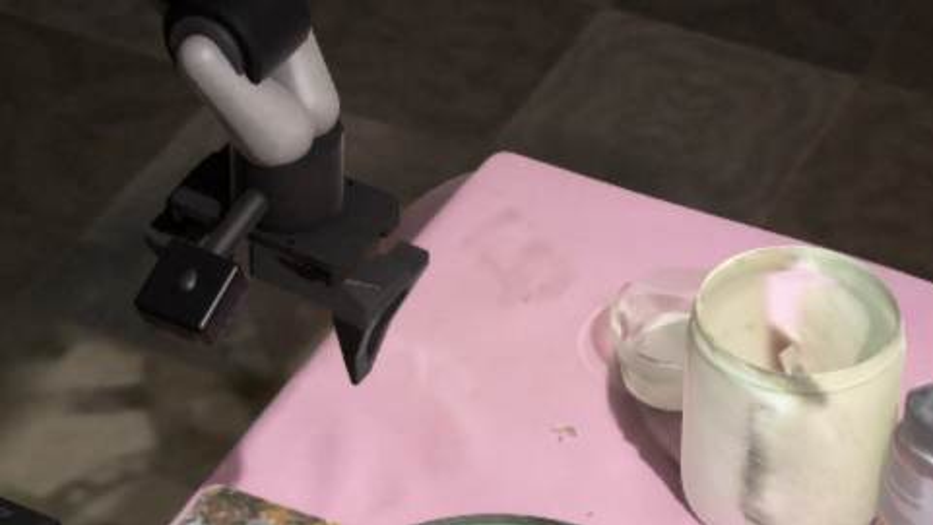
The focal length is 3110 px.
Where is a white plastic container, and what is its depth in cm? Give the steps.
Pixel: (807, 353)
Edges: (683, 393), (899, 402)
Span in pixels = sqrt((899 - 683)**2 + (402 - 393)**2) = 216 px
Physical span ~ 12.1 cm
Depth = focal length * physical span / span in pixels = 3110 * 12.1 / 216 = 174.2 cm
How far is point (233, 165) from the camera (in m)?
1.562
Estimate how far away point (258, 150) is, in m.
1.532
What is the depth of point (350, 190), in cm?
159.9
